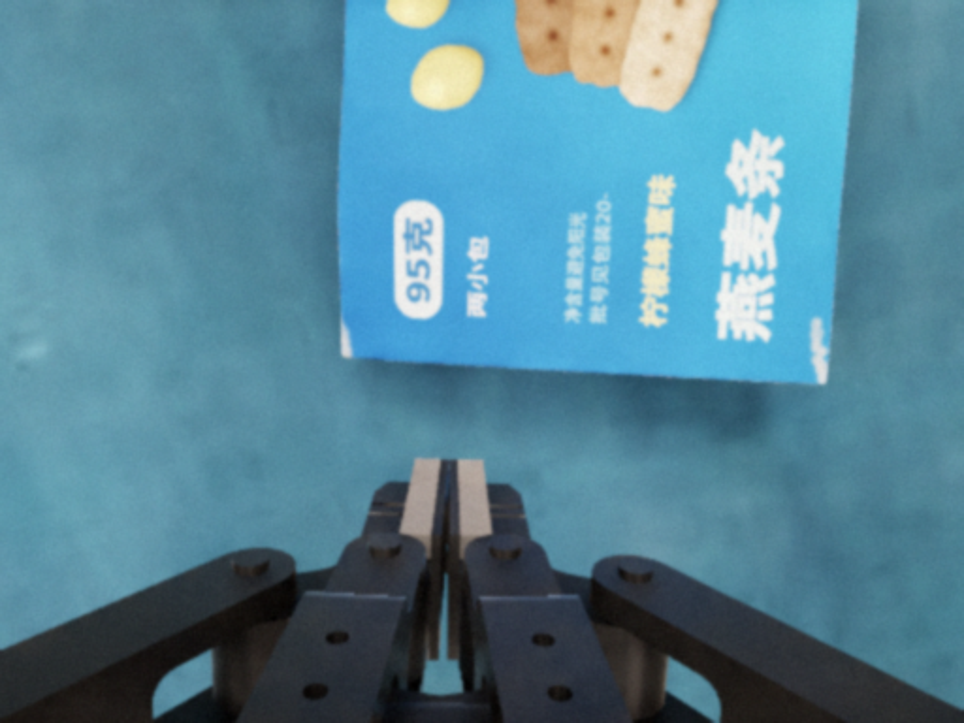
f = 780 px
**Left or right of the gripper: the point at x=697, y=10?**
Right.

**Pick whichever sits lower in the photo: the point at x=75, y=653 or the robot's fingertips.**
The point at x=75, y=653.

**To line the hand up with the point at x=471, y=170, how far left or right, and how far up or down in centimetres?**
0.5 centimeters right, 6.6 centimeters up.

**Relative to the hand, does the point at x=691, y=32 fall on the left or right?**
Right.

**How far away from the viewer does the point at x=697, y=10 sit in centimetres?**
Around 15.1 centimeters.

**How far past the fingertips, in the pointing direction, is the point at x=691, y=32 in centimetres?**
Around 1.9 centimeters.

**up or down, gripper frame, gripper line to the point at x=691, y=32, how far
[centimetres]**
9.2 centimeters up.

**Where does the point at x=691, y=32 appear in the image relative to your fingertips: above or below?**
Above.

